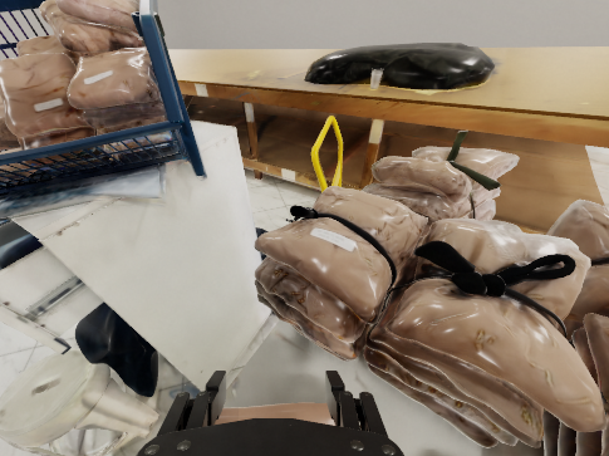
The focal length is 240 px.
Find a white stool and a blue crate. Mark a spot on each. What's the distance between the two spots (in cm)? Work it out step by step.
White stool: at (39, 408), depth: about 75.9 cm
Blue crate: at (167, 76), depth: about 35.8 cm
Difference across the image: about 96.4 cm
Depth difference = 75.9 - 35.8 = 40.1 cm
Total distance = sqrt(difference across the image^2 + depth difference^2) = sqrt(96.4^2 + 40.1^2) = 104.4 cm
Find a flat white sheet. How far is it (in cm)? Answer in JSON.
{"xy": [47, 201], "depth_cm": 43.9}
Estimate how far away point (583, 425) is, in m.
0.150
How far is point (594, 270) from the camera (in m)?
0.254
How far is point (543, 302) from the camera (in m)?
0.194
